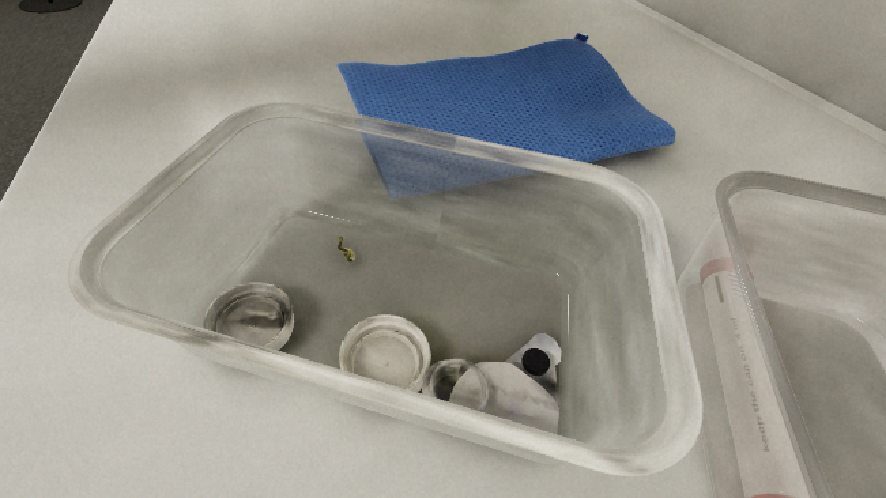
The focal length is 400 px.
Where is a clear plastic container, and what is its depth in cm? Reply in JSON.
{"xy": [460, 263], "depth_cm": 19.0}
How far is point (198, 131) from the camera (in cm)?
25.0
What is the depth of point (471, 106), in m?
0.26
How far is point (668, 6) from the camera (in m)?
0.46
